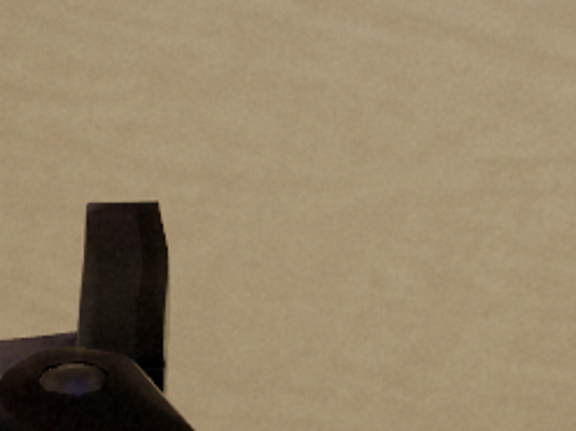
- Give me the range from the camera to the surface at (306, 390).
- 19.7 inches
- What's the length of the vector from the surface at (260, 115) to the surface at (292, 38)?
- 1.0 inches
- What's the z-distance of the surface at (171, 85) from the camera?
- 17.3 inches
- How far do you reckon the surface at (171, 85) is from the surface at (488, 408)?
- 6.0 inches
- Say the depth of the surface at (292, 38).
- 17.1 inches
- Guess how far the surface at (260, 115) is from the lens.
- 17.5 inches
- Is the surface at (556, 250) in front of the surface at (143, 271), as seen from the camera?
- no
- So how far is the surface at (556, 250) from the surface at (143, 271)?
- 13.5 inches
